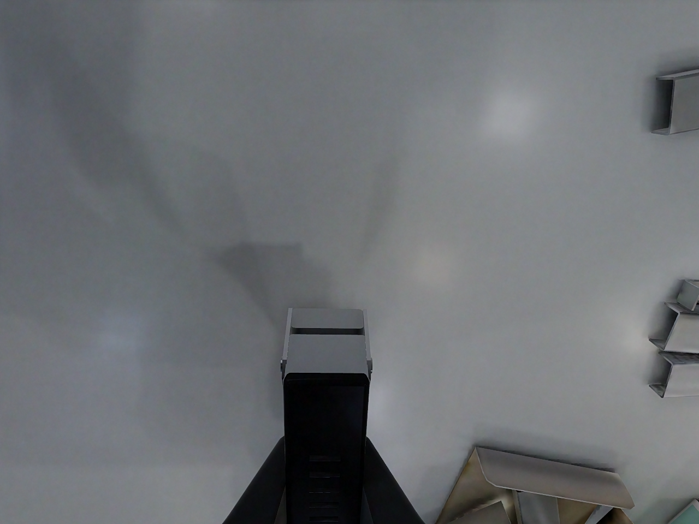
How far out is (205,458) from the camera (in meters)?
0.14

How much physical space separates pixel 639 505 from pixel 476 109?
0.15 meters

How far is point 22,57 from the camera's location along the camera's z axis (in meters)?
0.09

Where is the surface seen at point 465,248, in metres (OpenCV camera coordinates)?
(0.030, -0.004, 0.112)

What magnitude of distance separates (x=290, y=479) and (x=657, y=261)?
0.356 feet

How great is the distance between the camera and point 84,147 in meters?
0.10

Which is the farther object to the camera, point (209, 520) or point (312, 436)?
point (209, 520)

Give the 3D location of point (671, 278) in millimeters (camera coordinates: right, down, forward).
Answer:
(88, 5, 119)

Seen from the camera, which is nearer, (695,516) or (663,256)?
(663,256)

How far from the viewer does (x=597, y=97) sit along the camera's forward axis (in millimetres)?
100

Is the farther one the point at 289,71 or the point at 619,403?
the point at 619,403

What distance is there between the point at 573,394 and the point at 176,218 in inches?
4.92

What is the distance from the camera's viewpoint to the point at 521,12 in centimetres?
9.2

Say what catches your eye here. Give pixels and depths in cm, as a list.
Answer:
- black stapler (319, 380): 6.7 cm

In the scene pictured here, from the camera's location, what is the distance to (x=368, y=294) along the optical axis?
11.6 centimetres

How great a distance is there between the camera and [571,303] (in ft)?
0.39

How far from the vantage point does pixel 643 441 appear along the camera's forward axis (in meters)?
0.14

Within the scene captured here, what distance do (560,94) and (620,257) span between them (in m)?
0.05
